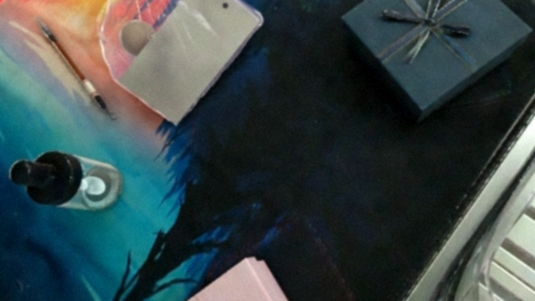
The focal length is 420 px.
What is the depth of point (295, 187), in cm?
54.7
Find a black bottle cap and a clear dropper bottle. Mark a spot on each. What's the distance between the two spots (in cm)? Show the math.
Black bottle cap: at (62, 174), depth ≈ 50.0 cm
Clear dropper bottle: at (103, 177), depth ≈ 55.7 cm
Offset in the image plane ≈ 2.7 cm
Depth offset = 55.7 − 50.0 = 5.7 cm
Distance = √(offset in the image plane² + depth offset²) = √(2.7² + 5.7²) = 6.3 cm
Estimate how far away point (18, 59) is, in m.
0.712
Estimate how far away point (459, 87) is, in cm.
48.2
